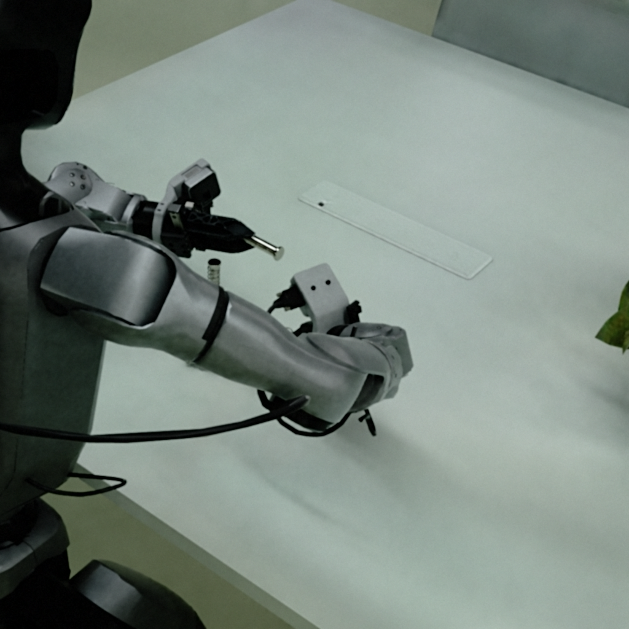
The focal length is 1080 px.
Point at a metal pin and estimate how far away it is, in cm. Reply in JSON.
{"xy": [262, 244], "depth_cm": 120.2}
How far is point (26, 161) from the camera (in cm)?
159.1
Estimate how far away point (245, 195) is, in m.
1.56
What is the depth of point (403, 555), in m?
1.06
